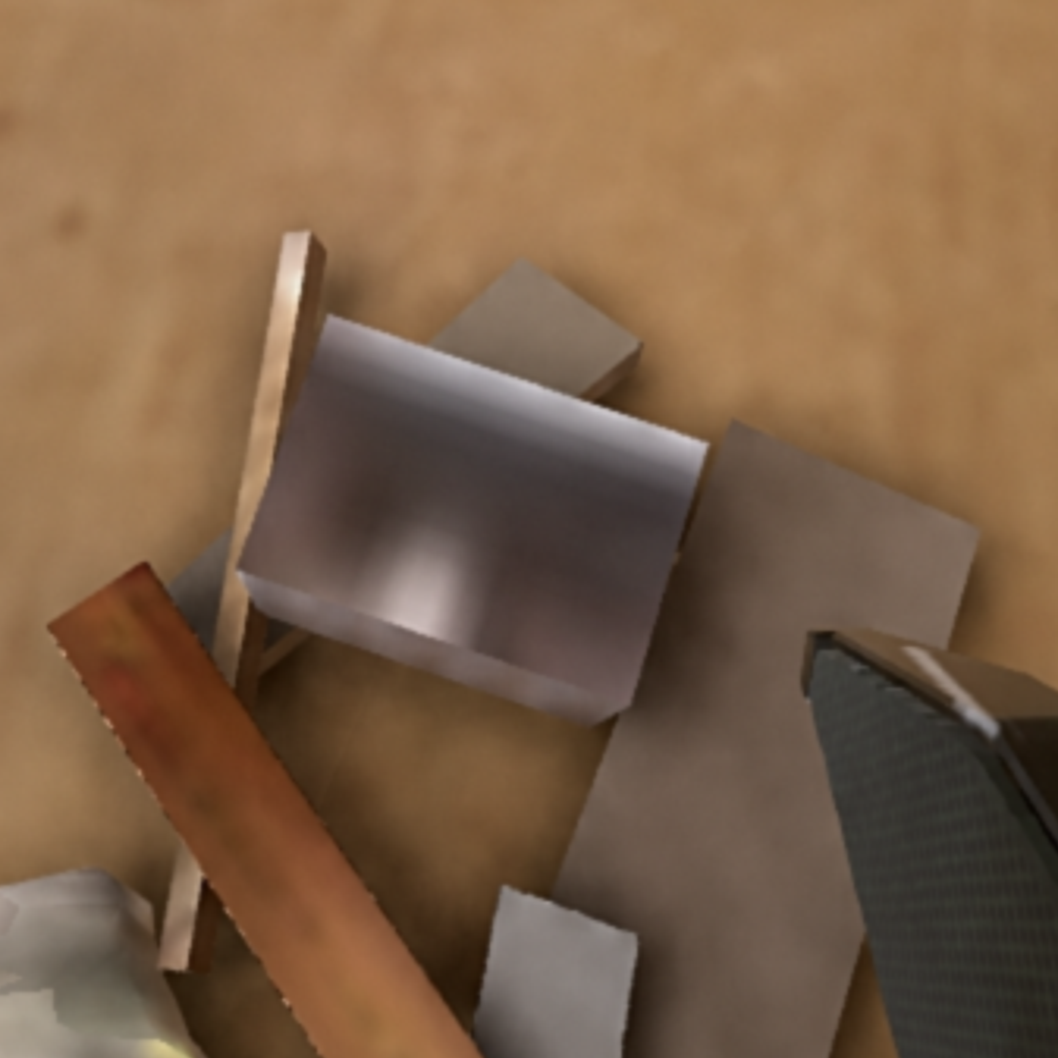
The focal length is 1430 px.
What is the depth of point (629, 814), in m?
0.20
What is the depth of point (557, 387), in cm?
22.0
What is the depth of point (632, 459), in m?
0.18
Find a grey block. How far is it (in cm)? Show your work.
Location: (403, 497)
Endpoints: (276, 458), (665, 591)
Span in the image = sqrt((665 - 276)^2 + (591 - 458)^2) = 411 px
Real span ≈ 5.1 cm
Distance from the camera = focal length * real span / span in the image = 1430 * 5.1 / 411 = 17.7 cm
